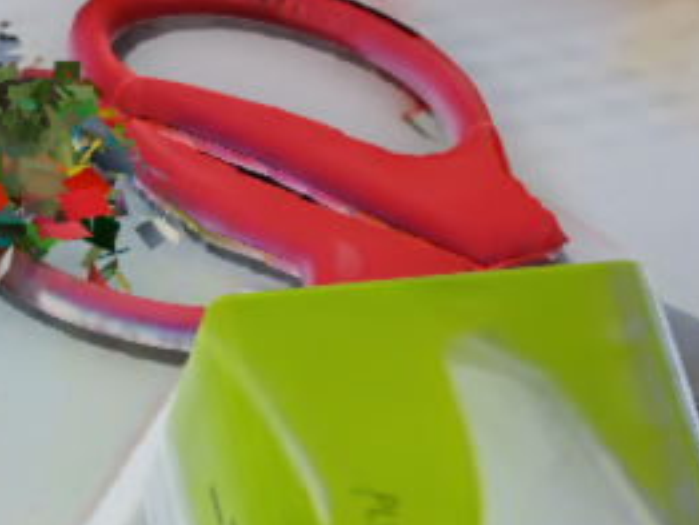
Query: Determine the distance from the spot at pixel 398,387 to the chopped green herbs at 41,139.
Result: 10.4 cm
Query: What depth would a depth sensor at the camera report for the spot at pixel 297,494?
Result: 82.1 cm
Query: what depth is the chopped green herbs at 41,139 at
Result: 91.2 cm
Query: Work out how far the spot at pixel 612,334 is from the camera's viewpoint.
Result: 85.4 cm
